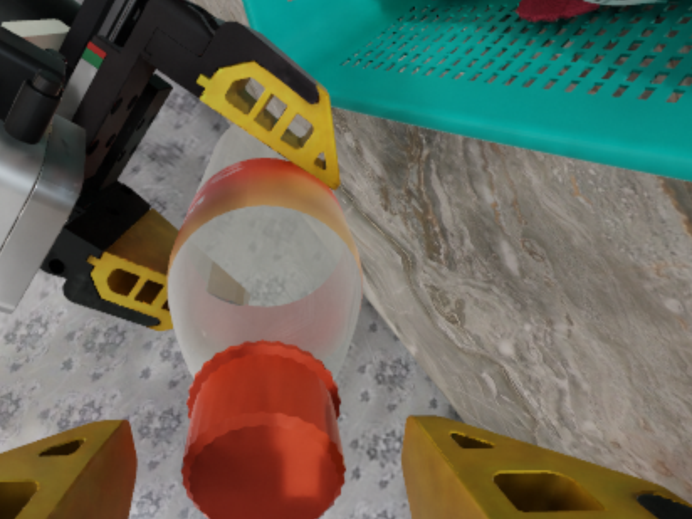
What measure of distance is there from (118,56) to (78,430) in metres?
0.112

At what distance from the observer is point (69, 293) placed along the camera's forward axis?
0.175 m

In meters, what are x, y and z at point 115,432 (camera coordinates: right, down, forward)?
(-0.040, 0.029, 0.081)

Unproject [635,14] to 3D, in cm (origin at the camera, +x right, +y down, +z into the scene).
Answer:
(12.4, -11.2, 25.6)

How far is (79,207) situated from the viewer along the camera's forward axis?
0.184m

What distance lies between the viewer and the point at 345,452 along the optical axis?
1.999ft

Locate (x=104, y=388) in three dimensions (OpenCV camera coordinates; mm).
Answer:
(-280, 145, 543)

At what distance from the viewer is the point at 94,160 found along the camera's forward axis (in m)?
0.167

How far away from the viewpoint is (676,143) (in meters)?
0.196

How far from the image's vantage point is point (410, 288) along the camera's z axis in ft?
1.913

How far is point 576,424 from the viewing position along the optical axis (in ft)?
1.651

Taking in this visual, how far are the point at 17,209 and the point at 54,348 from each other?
52.6 centimetres

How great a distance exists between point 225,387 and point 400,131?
1.281 ft

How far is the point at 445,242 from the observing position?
0.495m

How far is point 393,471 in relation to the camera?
2.038 feet
